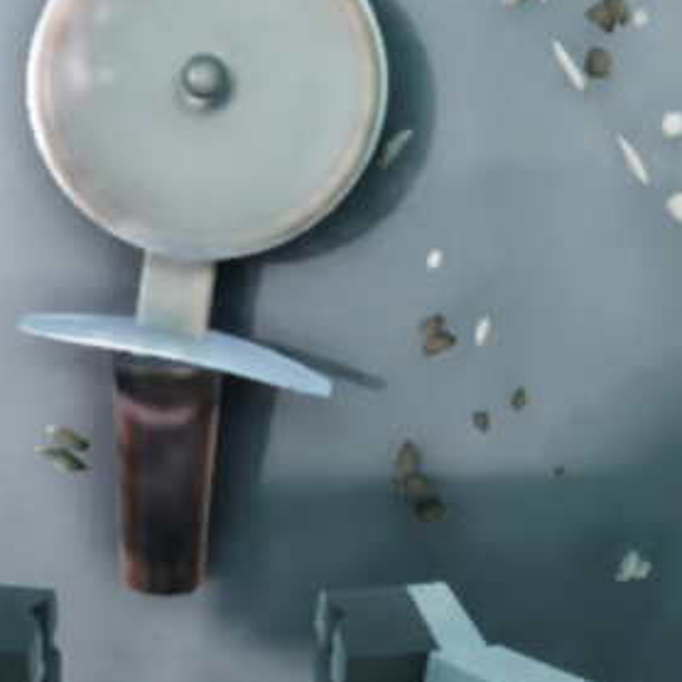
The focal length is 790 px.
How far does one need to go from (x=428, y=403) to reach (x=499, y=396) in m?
0.015

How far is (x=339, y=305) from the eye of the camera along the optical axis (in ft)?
0.487

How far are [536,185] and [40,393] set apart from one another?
104 mm

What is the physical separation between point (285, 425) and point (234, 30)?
0.240 feet

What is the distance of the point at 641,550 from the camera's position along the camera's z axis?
0.569 feet

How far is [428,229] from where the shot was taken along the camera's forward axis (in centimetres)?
15.0

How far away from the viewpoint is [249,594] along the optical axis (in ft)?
0.508

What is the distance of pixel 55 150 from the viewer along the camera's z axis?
125 millimetres

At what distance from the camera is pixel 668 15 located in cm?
15.4

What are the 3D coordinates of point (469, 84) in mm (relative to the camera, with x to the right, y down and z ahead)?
(26, -49, 147)

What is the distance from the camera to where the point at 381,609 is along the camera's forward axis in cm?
8.2

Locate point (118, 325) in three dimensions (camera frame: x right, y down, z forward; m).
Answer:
(-0.038, -0.003, 0.131)

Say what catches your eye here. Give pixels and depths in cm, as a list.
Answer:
- pizza cutter [202,143]: 12.7 cm

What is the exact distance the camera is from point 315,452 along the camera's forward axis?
152 millimetres
